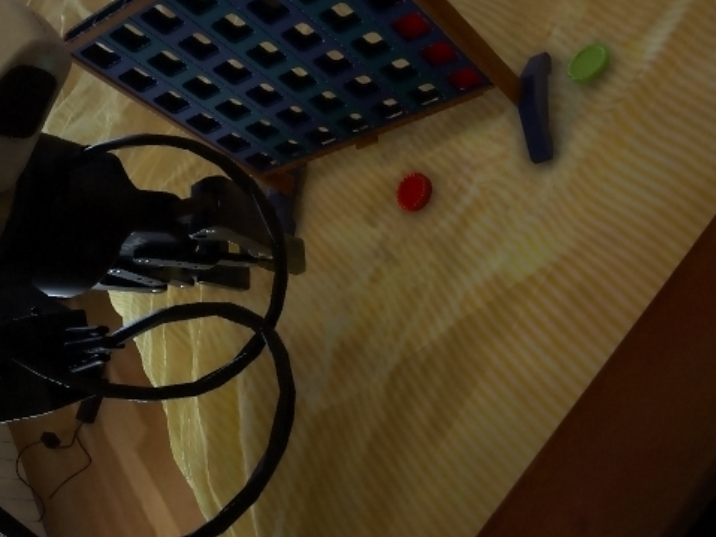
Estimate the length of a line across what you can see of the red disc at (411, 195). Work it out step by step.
True span ≈ 3.2 cm
Edge pixels: (403, 208), (425, 175)
Span in the image = √((425 − 403)² + (208 − 175)²) = 40 px
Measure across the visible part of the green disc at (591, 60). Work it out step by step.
True span ≈ 3.4 cm
Edge pixels: (572, 80), (606, 46)
Span in the image = √((606 − 572)² + (80 − 46)²) = 48 px
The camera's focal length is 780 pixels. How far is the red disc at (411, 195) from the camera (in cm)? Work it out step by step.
Distance from the camera = focal length × true span / span in the image = 780 × 3.2 / 40 = 62.4 cm
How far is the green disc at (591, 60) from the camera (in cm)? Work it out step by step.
Distance from the camera = focal length × true span / span in the image = 780 × 3.4 / 48 = 55.2 cm
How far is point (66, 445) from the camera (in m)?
2.14
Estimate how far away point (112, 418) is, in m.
2.07
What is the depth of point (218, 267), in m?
0.48
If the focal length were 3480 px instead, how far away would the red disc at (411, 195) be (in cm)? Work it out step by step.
Distance from the camera = focal length × true span / span in the image = 3480 × 3.2 / 40 = 278.4 cm
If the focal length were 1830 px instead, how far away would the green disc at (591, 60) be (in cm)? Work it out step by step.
Distance from the camera = focal length × true span / span in the image = 1830 × 3.4 / 48 = 129.6 cm
